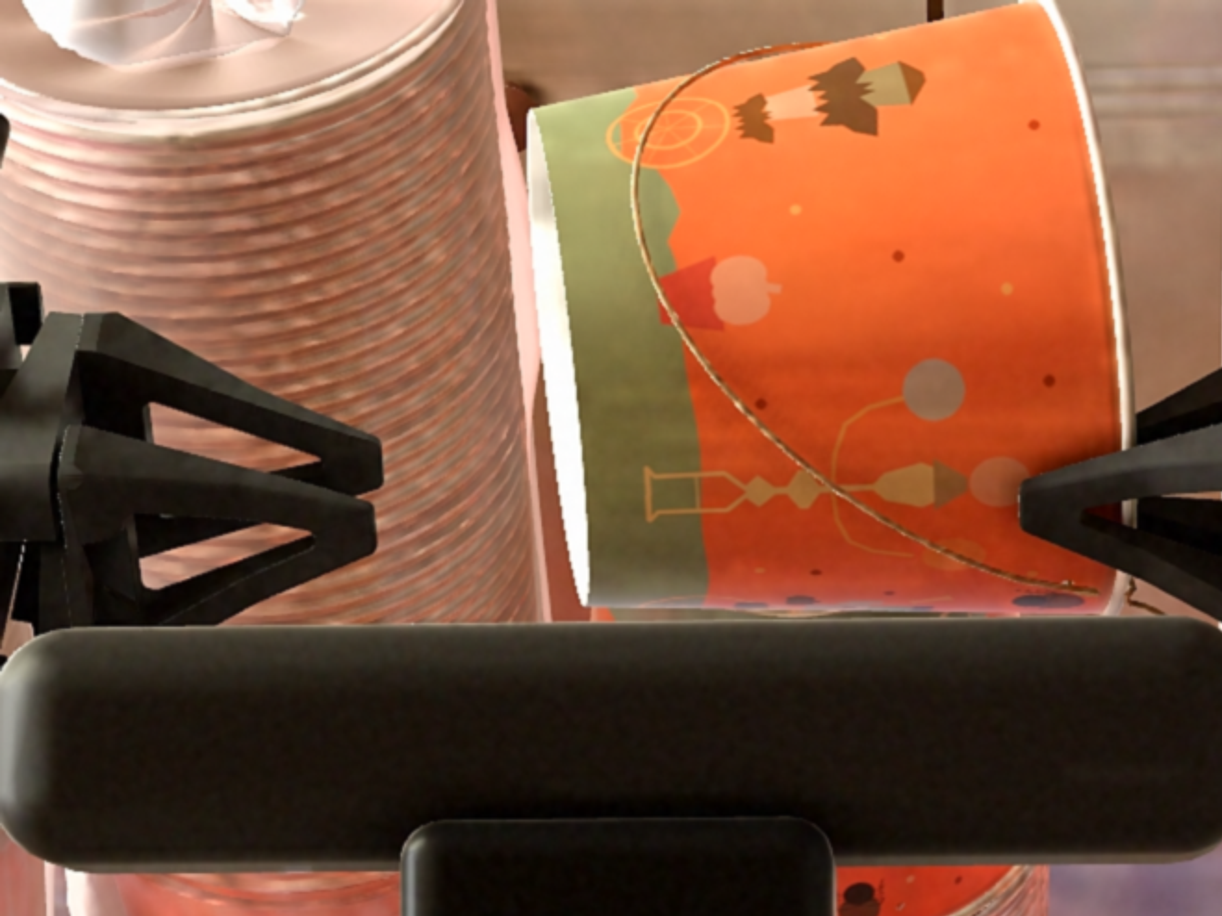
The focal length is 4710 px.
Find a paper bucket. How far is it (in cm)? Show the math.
Location: (931, 330)
Opposite edges: (797, 42), (870, 609)
Apparent size = √((870 − 797)² + (609 − 42)²) = 572 px
True size ≈ 14.5 cm
Depth = focal length × true size / apparent size = 4710 × 14.5 / 572 = 119.4 cm
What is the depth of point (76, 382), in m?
1.17
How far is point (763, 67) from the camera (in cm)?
119.6
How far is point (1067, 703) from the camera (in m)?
0.65
